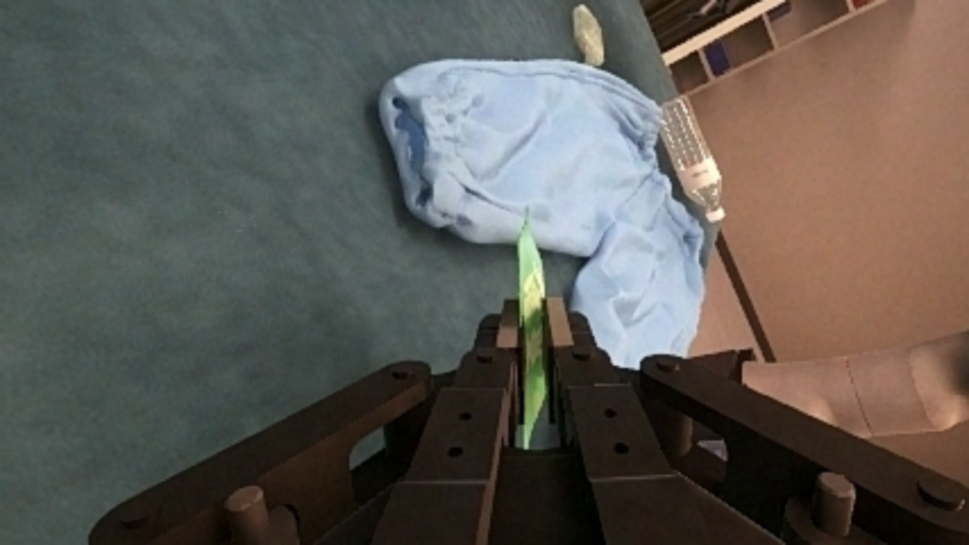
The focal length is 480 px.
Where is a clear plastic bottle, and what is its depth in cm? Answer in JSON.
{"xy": [700, 178], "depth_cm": 82.3}
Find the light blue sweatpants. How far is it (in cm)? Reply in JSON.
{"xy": [643, 250], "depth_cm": 52.7}
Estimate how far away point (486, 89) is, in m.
0.399
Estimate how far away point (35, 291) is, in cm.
15.6
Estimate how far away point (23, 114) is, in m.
0.167
